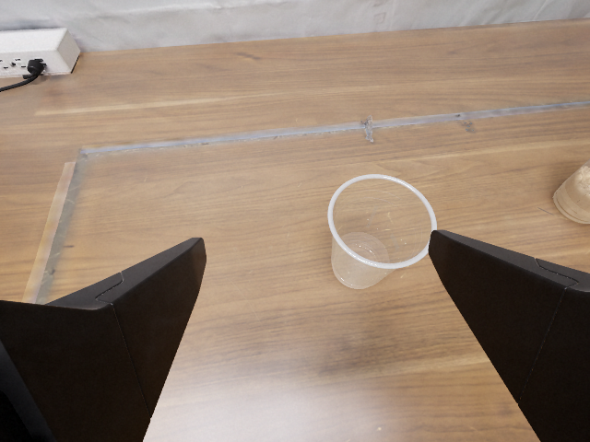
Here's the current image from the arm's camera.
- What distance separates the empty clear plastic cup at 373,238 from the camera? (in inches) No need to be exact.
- 14 inches
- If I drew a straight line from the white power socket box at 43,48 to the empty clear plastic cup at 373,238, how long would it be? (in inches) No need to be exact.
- 25 inches
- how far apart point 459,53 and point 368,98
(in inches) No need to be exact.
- 9 inches
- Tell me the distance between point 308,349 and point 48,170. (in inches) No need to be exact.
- 18 inches
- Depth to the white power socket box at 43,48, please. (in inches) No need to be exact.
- 20 inches
